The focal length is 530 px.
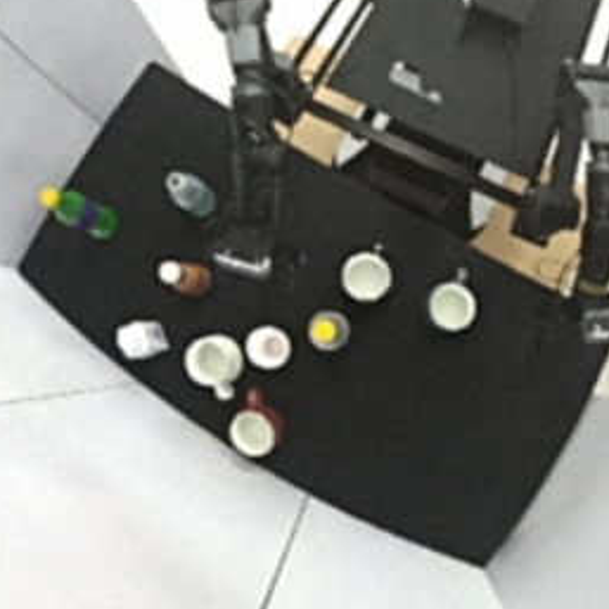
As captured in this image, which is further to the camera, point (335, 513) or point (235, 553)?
point (335, 513)

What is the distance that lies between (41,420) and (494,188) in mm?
974

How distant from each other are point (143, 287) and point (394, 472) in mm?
621

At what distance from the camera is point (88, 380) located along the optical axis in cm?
93.3

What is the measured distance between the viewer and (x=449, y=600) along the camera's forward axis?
790 mm

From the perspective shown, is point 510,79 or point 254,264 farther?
point 510,79

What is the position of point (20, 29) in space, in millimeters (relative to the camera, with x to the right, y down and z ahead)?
(-523, -416, 752)

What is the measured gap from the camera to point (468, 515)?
39.46 inches

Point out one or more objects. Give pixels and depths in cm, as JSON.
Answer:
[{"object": "white mug", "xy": [204, 354], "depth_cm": 107.4}]

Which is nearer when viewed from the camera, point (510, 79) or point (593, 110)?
point (593, 110)

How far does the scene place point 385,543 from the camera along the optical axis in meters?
0.95

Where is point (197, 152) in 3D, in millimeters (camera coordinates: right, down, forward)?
(-236, -312, 1100)

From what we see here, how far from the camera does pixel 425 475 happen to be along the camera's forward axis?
3.334ft

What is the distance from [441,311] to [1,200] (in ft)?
3.03

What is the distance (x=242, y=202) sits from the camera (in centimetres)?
73.0

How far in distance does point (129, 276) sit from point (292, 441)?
0.47m

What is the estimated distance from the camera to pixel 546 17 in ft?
3.50

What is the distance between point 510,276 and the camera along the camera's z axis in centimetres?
100.6
